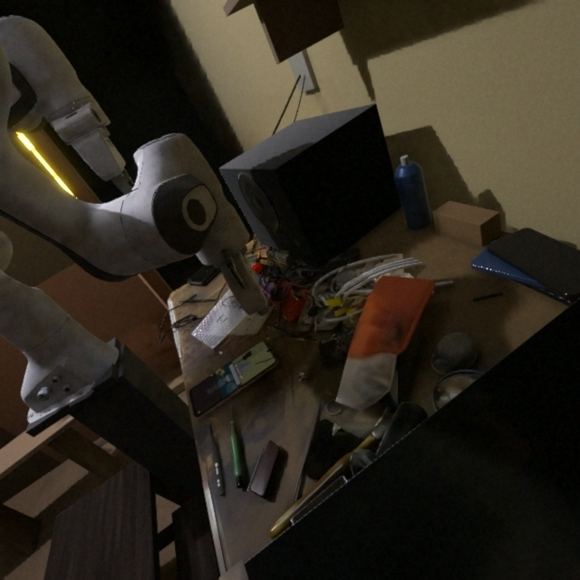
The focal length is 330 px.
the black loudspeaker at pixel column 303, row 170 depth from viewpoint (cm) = 62.8
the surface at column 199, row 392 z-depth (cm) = 57.3
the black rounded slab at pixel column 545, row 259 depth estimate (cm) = 45.7
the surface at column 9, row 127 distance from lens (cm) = 53.4
